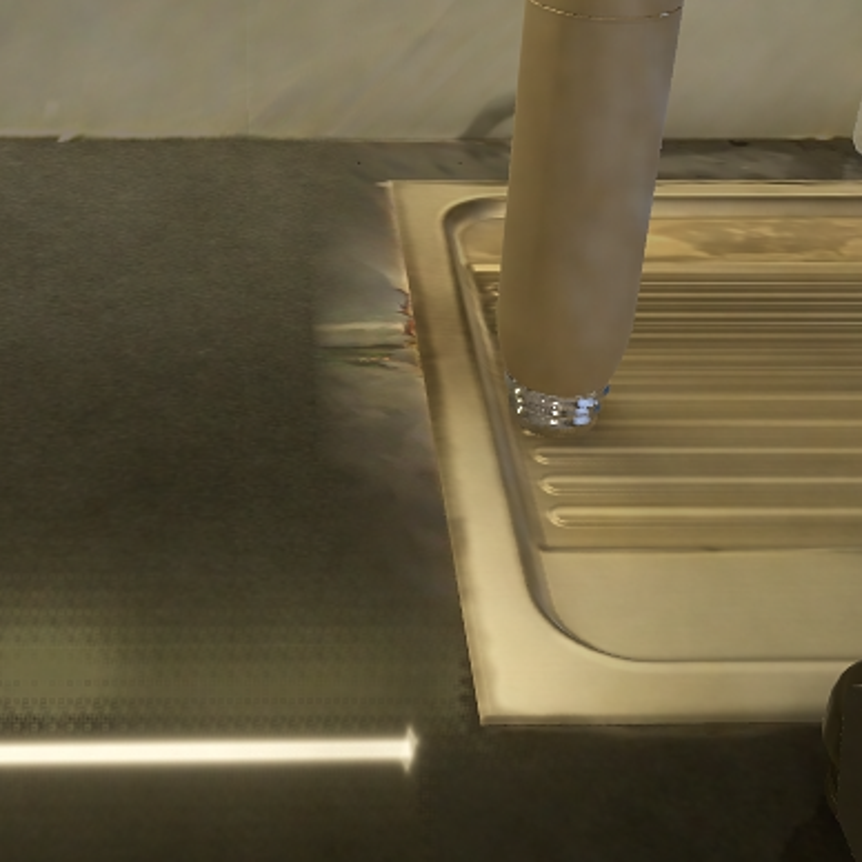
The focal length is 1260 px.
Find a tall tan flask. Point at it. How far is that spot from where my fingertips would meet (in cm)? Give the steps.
Where the fingertips would meet: pixel (386, 762), depth ≈ 12.4 cm
Tall tan flask: pixel (580, 67), depth ≈ 52.2 cm
Forward = object depth - fingertip depth = 52.2 - 12.4 = 39.8 cm
Right of the fingertips ≈ 10.7 cm
Down from the fingertips ≈ -14.0 cm
Straight-line distance = √(forward² + right² + down²) = √(39.8² + 10.7² + (-14.0)²) = 43.5 cm
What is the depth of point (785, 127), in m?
0.924
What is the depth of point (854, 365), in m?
0.688
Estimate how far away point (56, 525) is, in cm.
55.5
